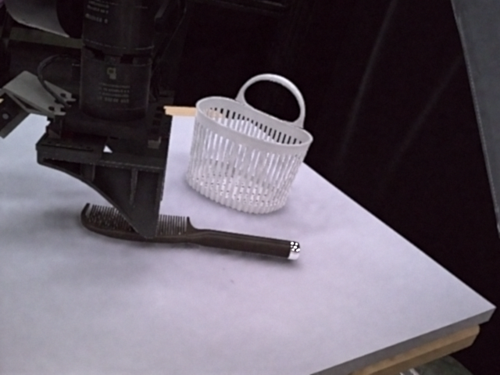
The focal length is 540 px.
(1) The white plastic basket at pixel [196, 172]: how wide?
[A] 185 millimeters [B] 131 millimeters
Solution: [B] 131 millimeters
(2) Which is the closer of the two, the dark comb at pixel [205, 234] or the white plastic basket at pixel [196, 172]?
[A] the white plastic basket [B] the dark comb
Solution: [B] the dark comb
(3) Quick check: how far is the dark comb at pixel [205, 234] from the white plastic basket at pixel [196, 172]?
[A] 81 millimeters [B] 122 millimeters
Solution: [B] 122 millimeters
